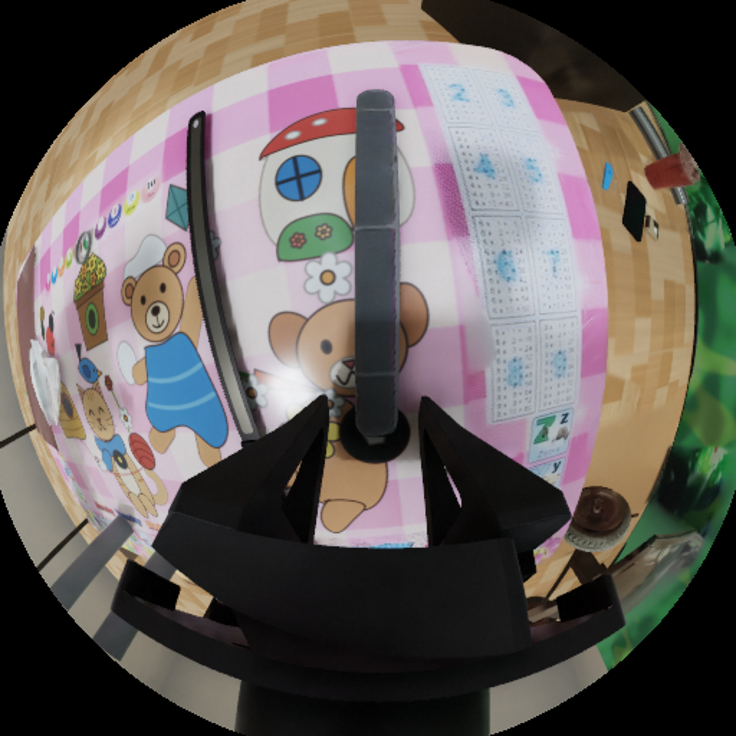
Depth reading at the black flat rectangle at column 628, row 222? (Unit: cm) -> Approximately 32.2 cm
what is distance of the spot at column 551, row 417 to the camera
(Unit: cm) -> Approximately 12.6 cm
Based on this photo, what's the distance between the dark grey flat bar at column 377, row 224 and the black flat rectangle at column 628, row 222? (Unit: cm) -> Approximately 67.0 cm
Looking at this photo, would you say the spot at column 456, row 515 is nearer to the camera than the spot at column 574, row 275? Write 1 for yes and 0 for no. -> 1
